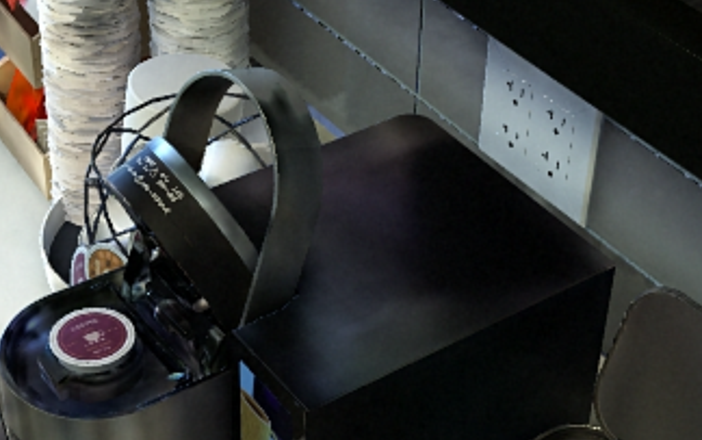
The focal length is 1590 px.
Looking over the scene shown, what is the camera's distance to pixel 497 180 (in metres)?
1.041

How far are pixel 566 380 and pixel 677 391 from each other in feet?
0.237

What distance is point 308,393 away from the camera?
882 mm

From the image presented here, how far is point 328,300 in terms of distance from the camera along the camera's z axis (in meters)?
0.944

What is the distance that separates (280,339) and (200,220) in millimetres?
85

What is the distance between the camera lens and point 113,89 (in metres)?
1.400

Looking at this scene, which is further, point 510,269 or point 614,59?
point 510,269

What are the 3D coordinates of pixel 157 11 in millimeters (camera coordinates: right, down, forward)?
(-166, -178, 1356)

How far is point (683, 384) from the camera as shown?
97.6 cm

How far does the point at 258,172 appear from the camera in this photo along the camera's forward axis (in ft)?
3.416

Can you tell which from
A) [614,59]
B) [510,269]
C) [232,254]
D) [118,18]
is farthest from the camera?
[118,18]

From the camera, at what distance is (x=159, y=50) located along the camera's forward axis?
1.385m

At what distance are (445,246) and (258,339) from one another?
142 mm

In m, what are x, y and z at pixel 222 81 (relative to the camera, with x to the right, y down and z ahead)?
(-0.078, -0.084, 0.961)

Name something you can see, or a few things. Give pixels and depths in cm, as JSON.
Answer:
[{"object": "black wire rack", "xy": [113, 217], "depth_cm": 121.6}, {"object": "coffee pod", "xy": [98, 330], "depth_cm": 95.1}]

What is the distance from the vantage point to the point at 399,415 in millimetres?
926

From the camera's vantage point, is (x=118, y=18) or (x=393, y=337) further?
(x=118, y=18)

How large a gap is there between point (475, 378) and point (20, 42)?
68.1 centimetres
